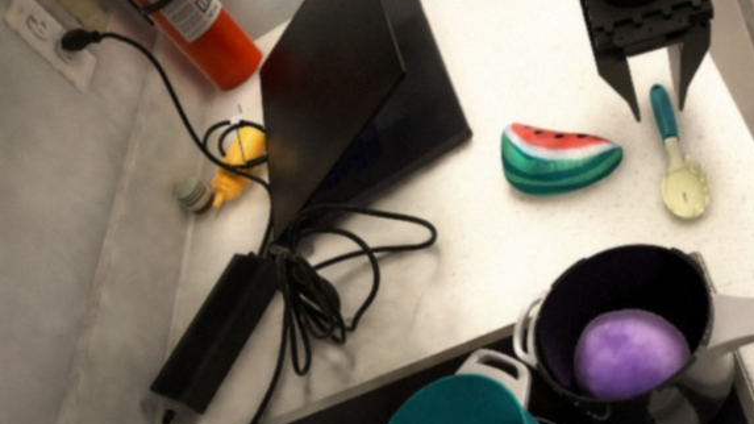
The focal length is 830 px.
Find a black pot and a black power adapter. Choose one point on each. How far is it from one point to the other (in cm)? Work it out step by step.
Black pot: at (683, 402), depth ≈ 49.5 cm
Black power adapter: at (223, 323), depth ≈ 82.7 cm
Difference across the image ≈ 35.6 cm
Depth difference = 82.7 - 49.5 = 33.2 cm
Total distance = √(difference across the image² + depth difference²) = √(35.6² + 33.2²) = 48.7 cm
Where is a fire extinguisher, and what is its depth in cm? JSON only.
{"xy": [204, 34], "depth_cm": 110.8}
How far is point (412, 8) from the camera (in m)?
1.005
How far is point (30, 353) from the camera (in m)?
0.755
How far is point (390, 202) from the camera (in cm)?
84.3
